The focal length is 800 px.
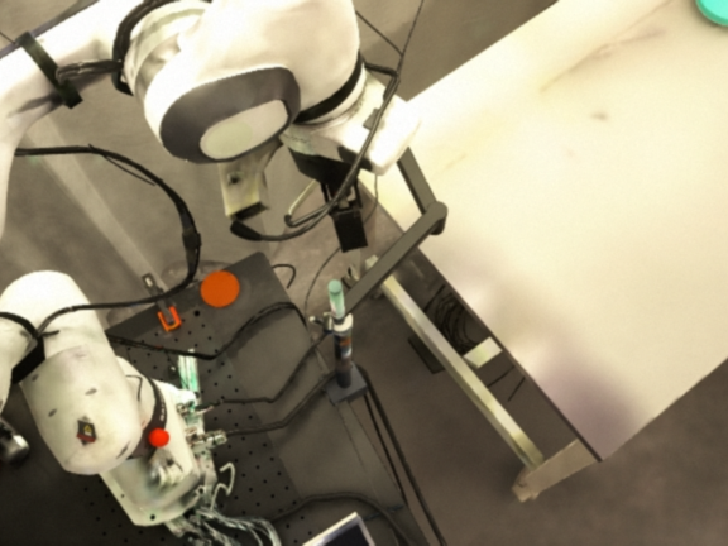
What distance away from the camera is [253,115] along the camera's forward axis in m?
0.575

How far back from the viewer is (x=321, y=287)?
89.39 inches

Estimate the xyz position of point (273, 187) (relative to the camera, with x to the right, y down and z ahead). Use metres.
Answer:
(-0.235, -0.221, 2.057)

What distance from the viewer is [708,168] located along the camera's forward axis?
157.4 centimetres

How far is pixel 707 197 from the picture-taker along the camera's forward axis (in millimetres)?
1551

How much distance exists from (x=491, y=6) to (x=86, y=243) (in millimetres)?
1310

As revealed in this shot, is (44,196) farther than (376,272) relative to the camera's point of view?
Yes

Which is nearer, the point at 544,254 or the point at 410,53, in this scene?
the point at 544,254

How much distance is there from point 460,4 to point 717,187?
924 millimetres

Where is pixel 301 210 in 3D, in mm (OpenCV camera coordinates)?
(-186, -186, 2361)

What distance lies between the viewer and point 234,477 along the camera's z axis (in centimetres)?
124.2

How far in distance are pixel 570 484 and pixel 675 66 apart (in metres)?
1.053

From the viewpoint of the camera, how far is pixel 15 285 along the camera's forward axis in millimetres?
908

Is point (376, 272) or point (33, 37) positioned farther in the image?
point (376, 272)

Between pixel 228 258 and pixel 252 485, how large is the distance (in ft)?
3.529

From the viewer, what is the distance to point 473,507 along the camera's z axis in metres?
2.049

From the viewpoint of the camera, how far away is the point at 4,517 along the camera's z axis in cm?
122.9
